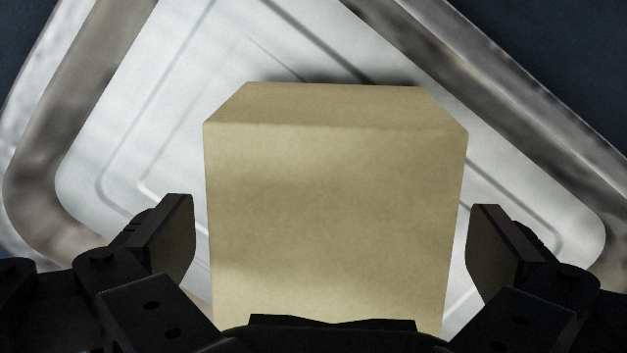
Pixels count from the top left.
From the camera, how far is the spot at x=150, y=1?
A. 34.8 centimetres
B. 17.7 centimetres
B
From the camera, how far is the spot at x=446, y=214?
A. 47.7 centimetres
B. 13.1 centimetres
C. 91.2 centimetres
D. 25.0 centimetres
B
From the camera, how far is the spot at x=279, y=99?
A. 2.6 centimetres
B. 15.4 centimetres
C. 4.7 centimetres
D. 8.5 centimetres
B
